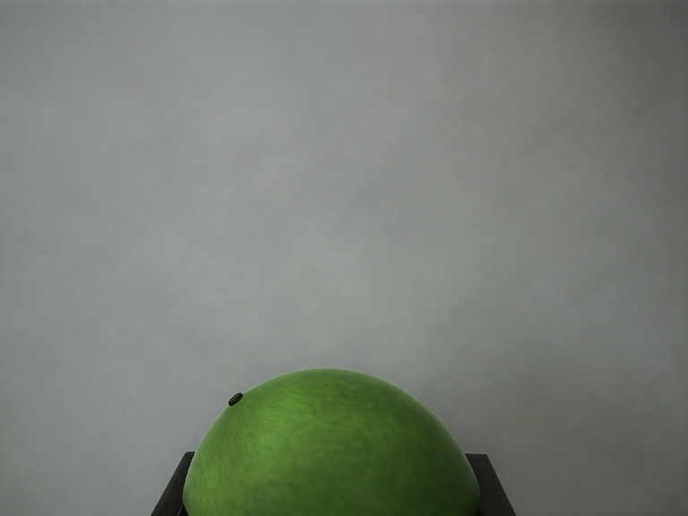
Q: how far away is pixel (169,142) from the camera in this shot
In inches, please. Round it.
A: 7 inches
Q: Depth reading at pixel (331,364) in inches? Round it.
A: 8 inches
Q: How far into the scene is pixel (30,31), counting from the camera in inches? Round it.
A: 7 inches
